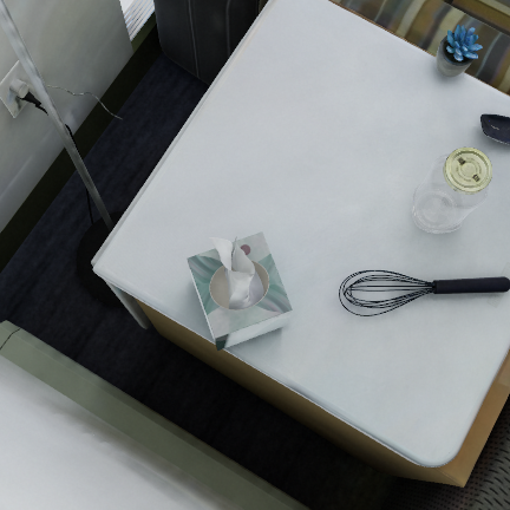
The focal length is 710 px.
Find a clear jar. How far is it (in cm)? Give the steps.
Pixel: (450, 211)
Endpoints: (423, 181), (466, 216)
Size in the image = sqrt((466 - 423)^2 + (216 - 181)^2) = 55 px
Real size: about 8.0 cm
Depth = focal length * real size / size in the image = 710 * 8.0 / 55 = 103.3 cm
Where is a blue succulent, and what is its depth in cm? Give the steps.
Pixel: (463, 48)
Endpoints: (443, 37), (470, 64)
Size in the image = sqrt((470 - 443)^2 + (64 - 37)^2) = 38 px
Real size: about 6.2 cm
Depth = focal length * real size / size in the image = 710 * 6.2 / 38 = 115.8 cm
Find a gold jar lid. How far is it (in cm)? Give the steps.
Pixel: (476, 170)
Endpoints: (442, 171), (491, 171)
Size in the image = 491 - 442 = 49 px
Real size: about 6.7 cm
Depth = focal length * real size / size in the image = 710 * 6.7 / 49 = 97.1 cm
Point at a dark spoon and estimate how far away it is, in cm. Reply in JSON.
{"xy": [508, 126], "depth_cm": 116.7}
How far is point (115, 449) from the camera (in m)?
1.064
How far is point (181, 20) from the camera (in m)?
1.663
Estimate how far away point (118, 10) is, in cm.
159.5
